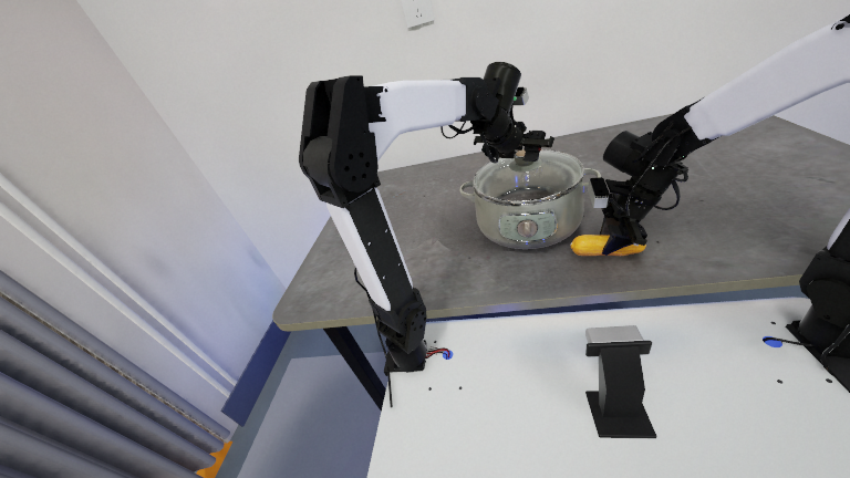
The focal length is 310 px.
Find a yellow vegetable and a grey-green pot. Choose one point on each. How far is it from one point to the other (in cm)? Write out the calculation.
Yellow vegetable: pixel (586, 245), depth ≈ 63.6 cm
Grey-green pot: pixel (565, 210), depth ≈ 64.4 cm
Offset across the image ≈ 8.1 cm
Depth offset = 64.4 - 63.6 = 0.8 cm
Straight-line distance = √(offset across the image² + depth offset²) = √(8.1² + 0.8²) = 8.1 cm
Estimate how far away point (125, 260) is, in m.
1.06
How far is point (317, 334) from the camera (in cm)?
170.1
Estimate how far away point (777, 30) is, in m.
0.93
